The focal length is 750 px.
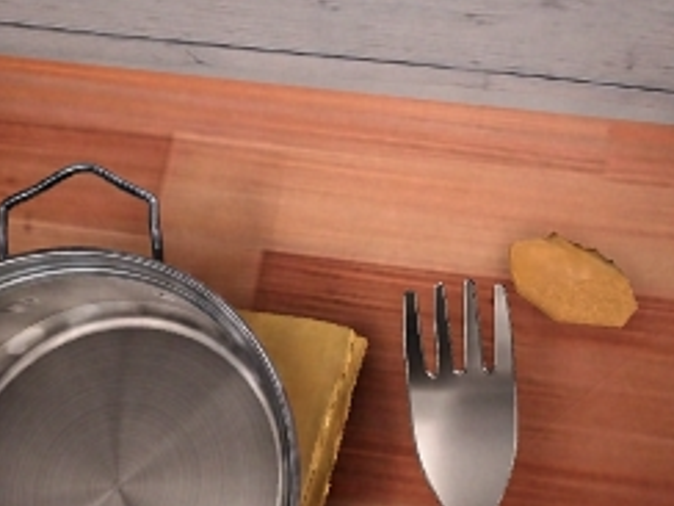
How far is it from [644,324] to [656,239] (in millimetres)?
24

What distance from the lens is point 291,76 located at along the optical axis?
0.724 feet

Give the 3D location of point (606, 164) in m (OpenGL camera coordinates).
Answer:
(0.074, 0.024, -0.198)

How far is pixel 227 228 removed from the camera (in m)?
0.209

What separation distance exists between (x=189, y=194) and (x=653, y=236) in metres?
0.127

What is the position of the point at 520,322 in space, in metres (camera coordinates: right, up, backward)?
(0.048, -0.018, -0.188)

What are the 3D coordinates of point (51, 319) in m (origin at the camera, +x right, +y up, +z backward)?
(-0.068, -0.016, -0.193)

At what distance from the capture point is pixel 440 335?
165mm

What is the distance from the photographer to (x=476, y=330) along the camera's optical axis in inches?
6.46

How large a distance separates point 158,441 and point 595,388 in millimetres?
107

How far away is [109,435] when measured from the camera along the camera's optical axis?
18.7cm

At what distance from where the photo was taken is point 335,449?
182 mm

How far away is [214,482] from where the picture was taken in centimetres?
17.9

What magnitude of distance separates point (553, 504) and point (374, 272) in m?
0.075

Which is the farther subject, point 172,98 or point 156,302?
point 172,98

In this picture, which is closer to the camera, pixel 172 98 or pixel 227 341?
pixel 227 341

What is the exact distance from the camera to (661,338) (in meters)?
0.181

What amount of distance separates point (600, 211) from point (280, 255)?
0.286 ft

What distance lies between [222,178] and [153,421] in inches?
2.69

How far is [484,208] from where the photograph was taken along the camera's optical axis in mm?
199

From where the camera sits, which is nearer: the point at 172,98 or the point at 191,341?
the point at 191,341
